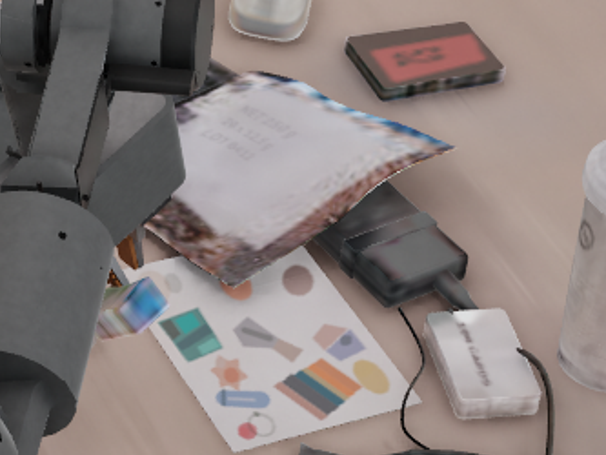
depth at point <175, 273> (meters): 2.08
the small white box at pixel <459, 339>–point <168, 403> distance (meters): 0.23
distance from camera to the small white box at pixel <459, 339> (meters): 2.03
